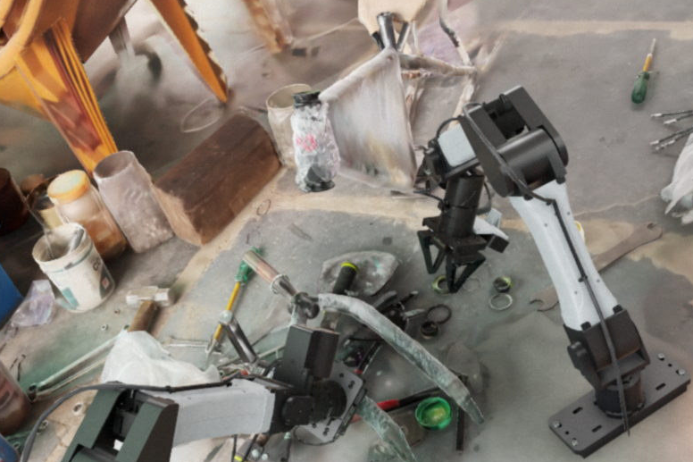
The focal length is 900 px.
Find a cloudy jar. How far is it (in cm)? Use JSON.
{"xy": [120, 169], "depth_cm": 183.8}
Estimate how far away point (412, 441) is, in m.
1.322
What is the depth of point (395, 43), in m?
1.637
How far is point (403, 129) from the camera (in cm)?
164.3
